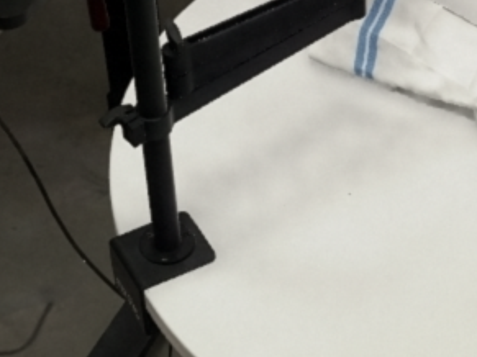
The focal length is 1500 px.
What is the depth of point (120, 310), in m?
2.279
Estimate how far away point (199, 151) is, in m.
1.632
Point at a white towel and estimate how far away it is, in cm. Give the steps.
Position in the image: (413, 58)
Opposite edges: (418, 94), (460, 15)
Size in the image = √((460 - 418)² + (94 - 15)²) = 89 px
Real size ≈ 10.1 cm
Distance from the camera = focal length · real size / size in the image = 1500 · 10.1 / 89 = 170.2 cm
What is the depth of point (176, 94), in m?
1.408
